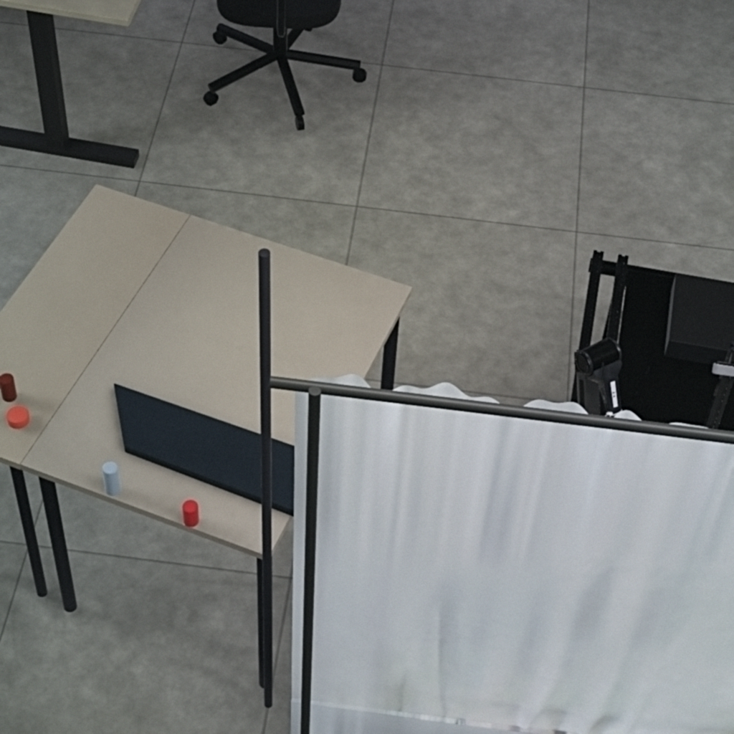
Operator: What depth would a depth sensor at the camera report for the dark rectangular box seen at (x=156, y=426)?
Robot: 4.24 m
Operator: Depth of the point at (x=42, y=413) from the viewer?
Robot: 4.29 m
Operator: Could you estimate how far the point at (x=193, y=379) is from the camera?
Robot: 4.38 m
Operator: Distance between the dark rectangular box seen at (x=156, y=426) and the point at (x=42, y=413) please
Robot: 0.31 m
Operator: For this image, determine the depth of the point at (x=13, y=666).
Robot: 4.64 m
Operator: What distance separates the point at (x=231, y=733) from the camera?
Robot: 4.54 m
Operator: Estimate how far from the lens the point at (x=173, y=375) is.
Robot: 4.39 m
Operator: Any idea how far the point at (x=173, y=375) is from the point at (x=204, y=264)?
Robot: 0.42 m
